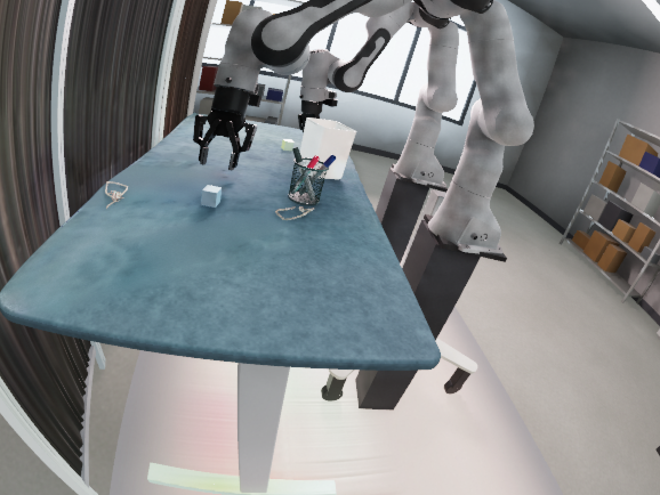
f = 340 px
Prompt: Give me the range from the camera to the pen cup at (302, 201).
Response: 82.3 cm

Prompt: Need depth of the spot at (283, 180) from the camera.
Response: 92.8 cm

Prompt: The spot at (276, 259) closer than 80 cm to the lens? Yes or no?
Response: yes

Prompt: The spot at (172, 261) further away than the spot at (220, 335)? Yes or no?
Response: yes

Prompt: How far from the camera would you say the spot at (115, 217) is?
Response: 58.1 cm

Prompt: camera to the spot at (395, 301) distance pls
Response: 56.0 cm

